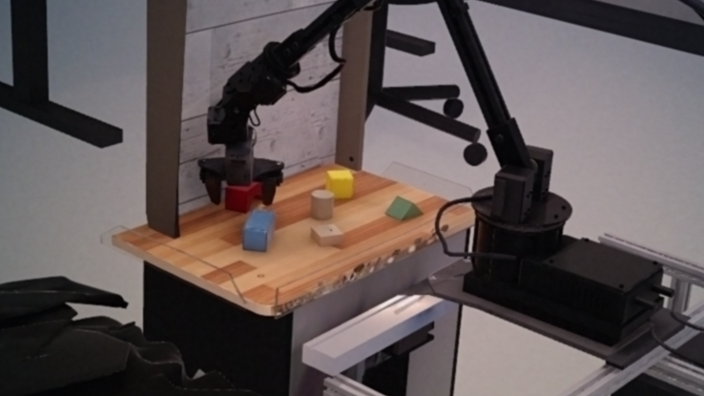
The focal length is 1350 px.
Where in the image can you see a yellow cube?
(337, 184)

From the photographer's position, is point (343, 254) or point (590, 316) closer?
point (590, 316)

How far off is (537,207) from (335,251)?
0.269 metres

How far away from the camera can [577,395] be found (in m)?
1.284

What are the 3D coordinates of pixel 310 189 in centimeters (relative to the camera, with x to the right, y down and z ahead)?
(-5.3, -1.1, 174.3)

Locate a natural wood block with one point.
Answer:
(331, 235)

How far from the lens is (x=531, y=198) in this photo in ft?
4.693

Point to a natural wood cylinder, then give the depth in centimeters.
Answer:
(319, 206), 164.4 centimeters

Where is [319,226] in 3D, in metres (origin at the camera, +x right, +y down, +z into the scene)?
(-0.039, 0.034, 1.597)

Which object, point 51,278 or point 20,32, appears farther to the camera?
point 20,32

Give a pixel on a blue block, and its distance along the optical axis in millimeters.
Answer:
(256, 226), 1550 millimeters

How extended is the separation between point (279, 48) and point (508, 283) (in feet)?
1.159

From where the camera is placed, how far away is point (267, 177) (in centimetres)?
160.8

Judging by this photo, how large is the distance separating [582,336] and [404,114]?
83.68 inches

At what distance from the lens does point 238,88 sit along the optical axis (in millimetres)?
1495

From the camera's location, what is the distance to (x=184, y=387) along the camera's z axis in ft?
4.281

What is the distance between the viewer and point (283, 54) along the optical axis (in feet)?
4.811

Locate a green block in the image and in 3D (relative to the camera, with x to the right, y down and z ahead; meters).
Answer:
(406, 207), at (0.068, 0.012, 1.669)

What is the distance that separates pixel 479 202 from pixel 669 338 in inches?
9.48

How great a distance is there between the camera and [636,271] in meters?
1.364

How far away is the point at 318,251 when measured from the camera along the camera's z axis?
156.6cm
